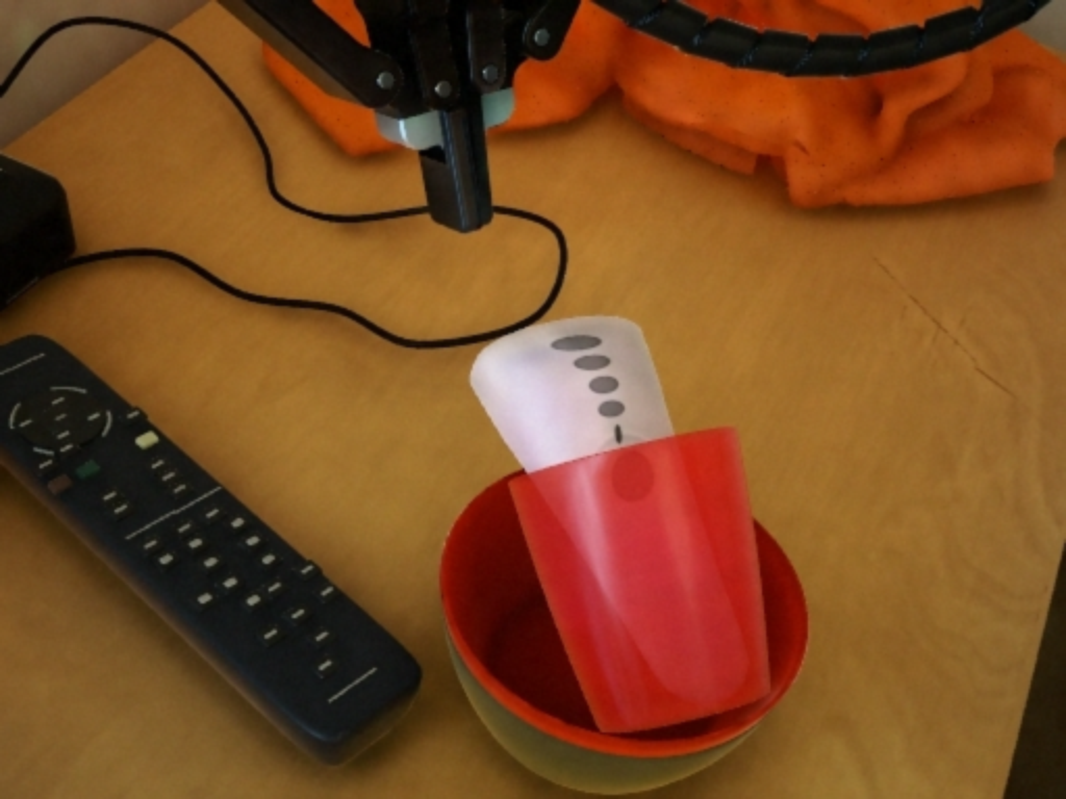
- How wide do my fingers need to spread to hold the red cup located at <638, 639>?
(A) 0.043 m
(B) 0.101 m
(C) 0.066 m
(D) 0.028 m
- C
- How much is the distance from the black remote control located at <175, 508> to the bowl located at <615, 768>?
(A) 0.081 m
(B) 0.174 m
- B
